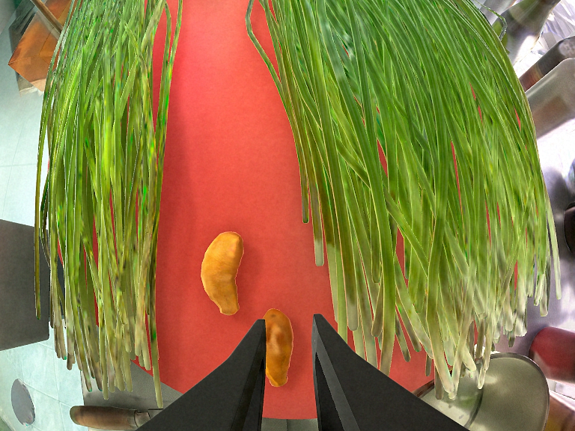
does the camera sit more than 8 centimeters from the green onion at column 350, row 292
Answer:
yep
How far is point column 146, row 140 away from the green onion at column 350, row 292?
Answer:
14.5 centimeters
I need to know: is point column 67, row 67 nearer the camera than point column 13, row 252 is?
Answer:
yep
